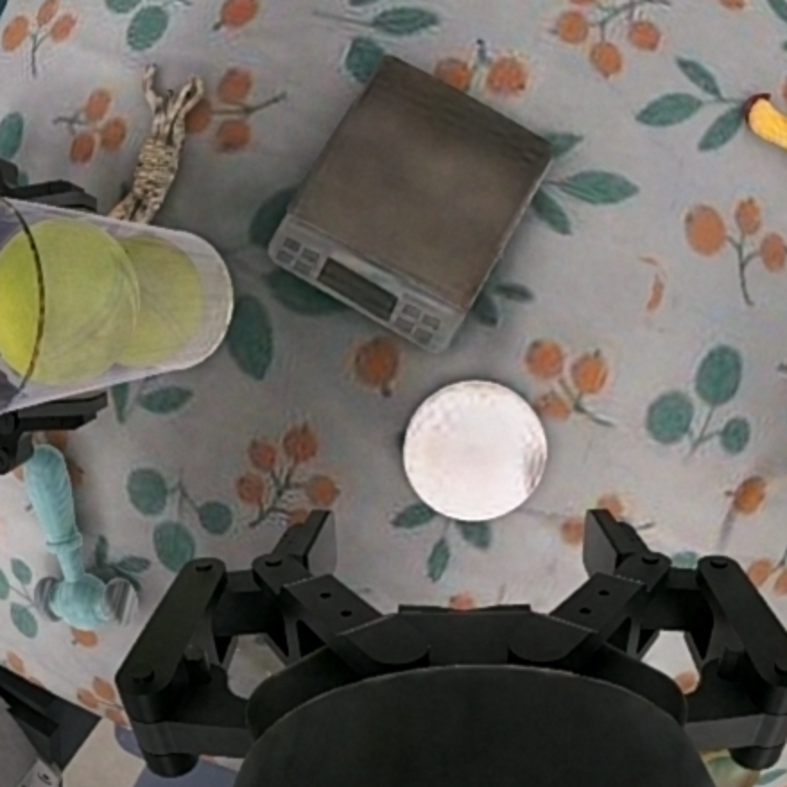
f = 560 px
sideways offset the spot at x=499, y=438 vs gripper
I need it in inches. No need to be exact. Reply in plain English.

Lining my fingers up with the spot at x=499, y=438 takes a sideways move of 1 in to the right.

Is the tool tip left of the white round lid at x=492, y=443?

yes

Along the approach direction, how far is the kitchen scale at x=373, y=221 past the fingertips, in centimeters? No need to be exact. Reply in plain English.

For the fingertips to be even with the kitchen scale at x=373, y=221, the arm must advance 9 cm.

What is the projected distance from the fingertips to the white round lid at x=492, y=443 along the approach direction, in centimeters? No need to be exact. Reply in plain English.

The forward offset of the white round lid at x=492, y=443 from the gripper's fingertips along the gripper's axis is 10 cm.

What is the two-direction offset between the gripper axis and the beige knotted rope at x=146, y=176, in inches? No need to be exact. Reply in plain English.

To center the beige knotted rope at x=146, y=176 on the tool axis, the gripper moves 7 in to the left and 6 in up.

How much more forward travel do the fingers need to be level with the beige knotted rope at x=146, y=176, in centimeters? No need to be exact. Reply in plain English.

The forward distance from the fingertips along the gripper's pointing direction to the beige knotted rope at x=146, y=176 is 10 cm.

